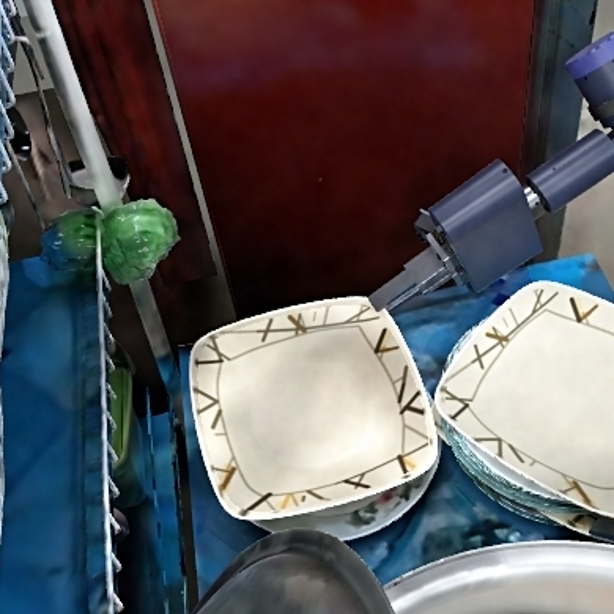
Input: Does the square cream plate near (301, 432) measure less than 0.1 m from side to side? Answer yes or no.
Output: no
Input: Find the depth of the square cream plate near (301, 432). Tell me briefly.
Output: About 0.844 m from the camera.
